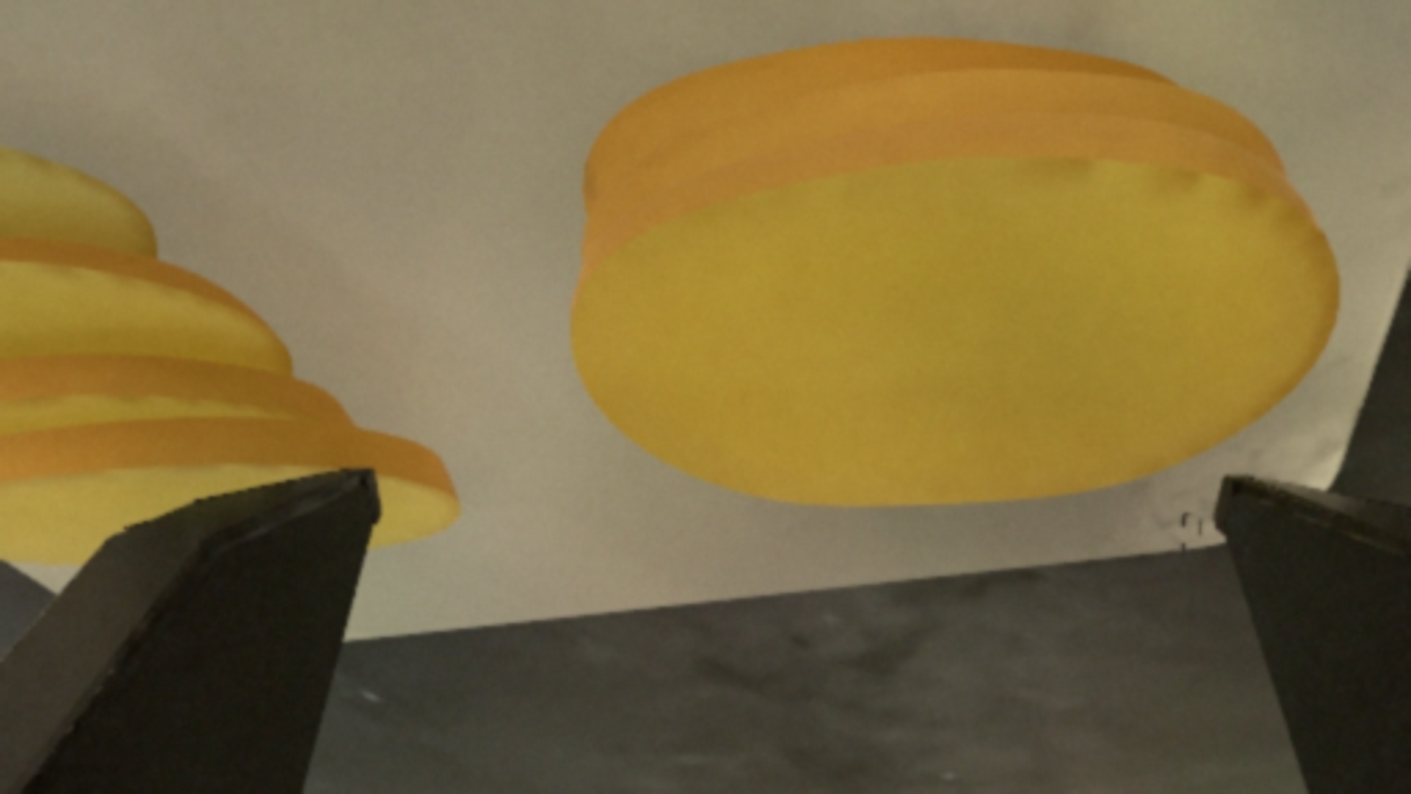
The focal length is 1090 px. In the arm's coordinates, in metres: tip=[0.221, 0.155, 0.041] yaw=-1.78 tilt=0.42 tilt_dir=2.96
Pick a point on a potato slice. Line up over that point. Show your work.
Potato slice: pixel (188, 392)
Where the gripper would land: (788, 407)
Gap right in the picture ≈ -0.063 m
Gap up in the picture ≈ 0.000 m
Picture right, in the arm's axes = (cos(yaw), sin(yaw)) = (cos(-1.78), sin(-1.78)) = (-0.208, -0.978)
Picture up, in the arm's axes = (-sin(yaw), cos(yaw)) = (0.978, -0.208)
Move = gap right × picture right + gap up × picture up = -0.063 × (-0.208, -0.978) + 0.000 × (0.978, -0.208) = (0.013, 0.062) m
Target = tip + move = (0.221, 0.155) + (0.013, 0.062) = (0.234, 0.217) m
Length of the move = √(0.013² + 0.062²) = 0.063 m
Already lined up (within 0.02 m)? 0.063 ≥ 0.02, so no
